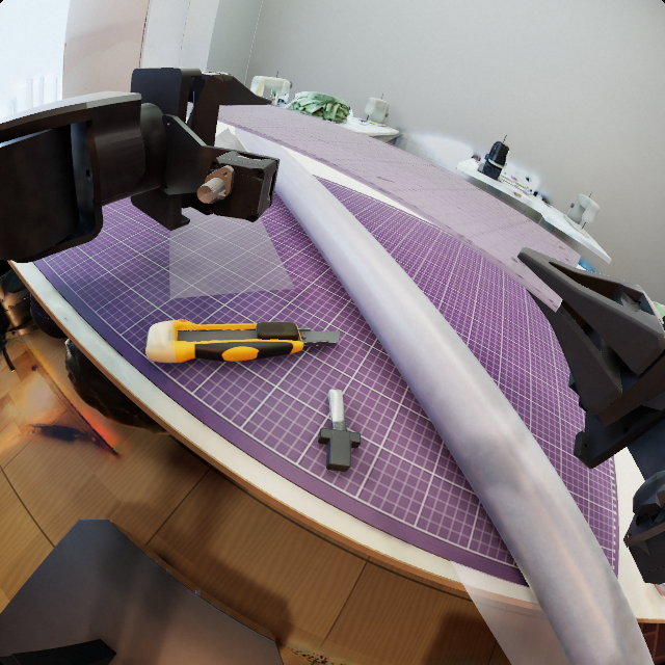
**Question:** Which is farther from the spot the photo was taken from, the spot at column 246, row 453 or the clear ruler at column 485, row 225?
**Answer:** Looks like the spot at column 246, row 453.

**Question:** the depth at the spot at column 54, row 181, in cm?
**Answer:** Depth: 9.8 centimeters.

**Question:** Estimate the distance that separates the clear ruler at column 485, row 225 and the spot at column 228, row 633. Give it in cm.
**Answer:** That's roughly 83.4 centimeters.

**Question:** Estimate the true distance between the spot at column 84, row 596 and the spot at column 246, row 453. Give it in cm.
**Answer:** Just about 73.9 centimeters.

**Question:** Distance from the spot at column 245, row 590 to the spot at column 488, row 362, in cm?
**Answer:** About 91.0 centimeters, straight-line.

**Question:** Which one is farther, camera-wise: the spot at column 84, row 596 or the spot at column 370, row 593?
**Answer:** The spot at column 370, row 593 is the more distant one.

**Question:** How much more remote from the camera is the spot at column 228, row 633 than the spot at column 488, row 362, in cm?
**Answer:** Close to 10.0 centimeters.

